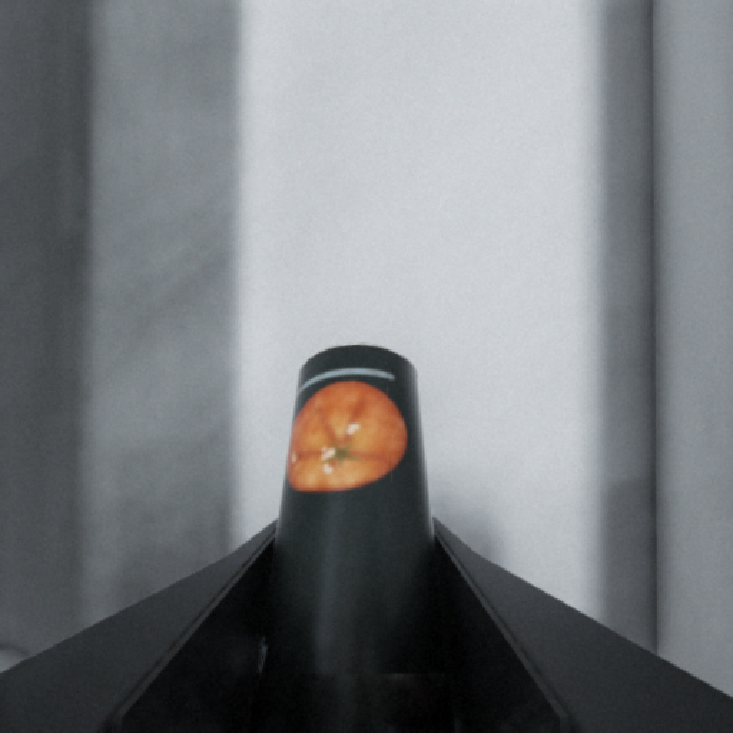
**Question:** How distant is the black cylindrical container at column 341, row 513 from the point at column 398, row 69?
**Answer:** 21 cm

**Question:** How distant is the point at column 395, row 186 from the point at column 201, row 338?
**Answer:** 14 cm

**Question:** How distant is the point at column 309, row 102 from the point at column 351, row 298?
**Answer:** 11 cm

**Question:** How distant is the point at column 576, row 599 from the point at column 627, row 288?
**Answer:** 13 cm

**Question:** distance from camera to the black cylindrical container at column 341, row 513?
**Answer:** 8 cm

